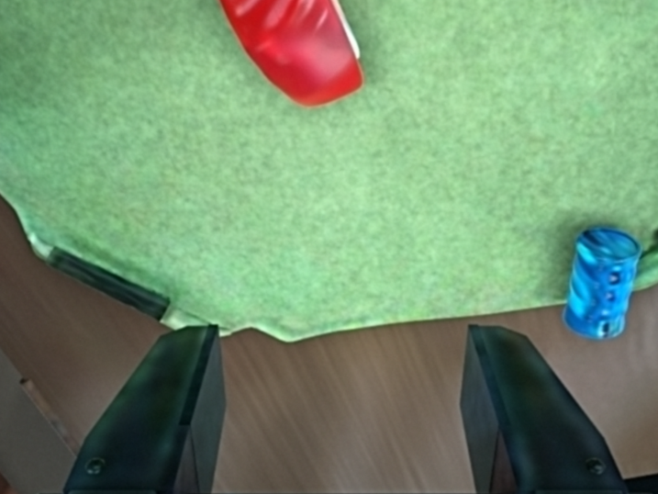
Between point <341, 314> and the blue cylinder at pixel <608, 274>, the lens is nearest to the blue cylinder at pixel <608, 274>.
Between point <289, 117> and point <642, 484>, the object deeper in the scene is point <642, 484>.
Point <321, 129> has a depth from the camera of 25.2 centimetres.
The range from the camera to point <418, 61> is 23.6 centimetres.
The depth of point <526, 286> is 28.1 centimetres.
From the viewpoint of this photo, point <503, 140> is 24.8 centimetres away.
